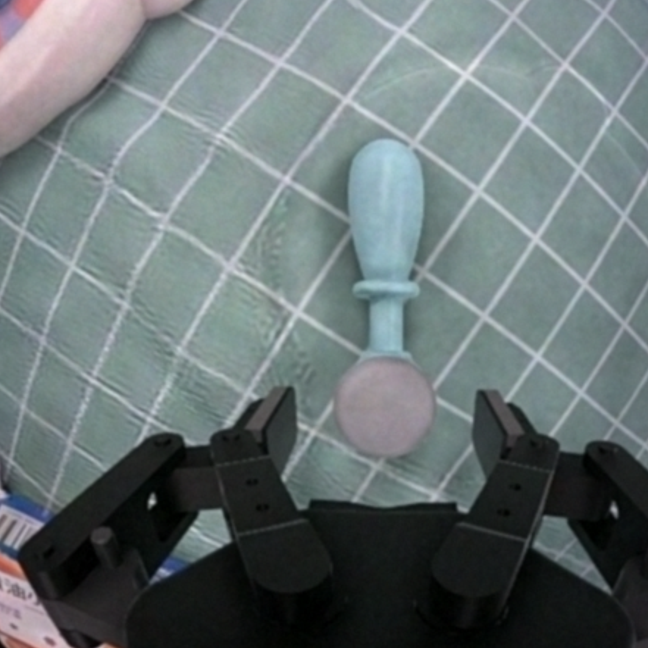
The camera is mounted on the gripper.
Is point (x=65, y=252) nearer to the camera than the blue toy hammer near (x=375, y=388), or the other way round?
A: the blue toy hammer near (x=375, y=388) B: point (x=65, y=252)

A

Is point (x=156, y=619) nearer to the camera than point (x=65, y=310), or the other way round?
A: point (x=65, y=310) B: point (x=156, y=619)

B

Is point (x=56, y=541) nearer to the camera than point (x=579, y=359), or the other way round?
A: point (x=579, y=359) B: point (x=56, y=541)

B

depth of point (x=391, y=403)
A: 48 cm B: 13 cm C: 7 cm D: 25 cm

B

Along the viewing direction, how far away is point (x=271, y=396)?
A: 7 cm B: 2 cm C: 4 cm D: 14 cm

D

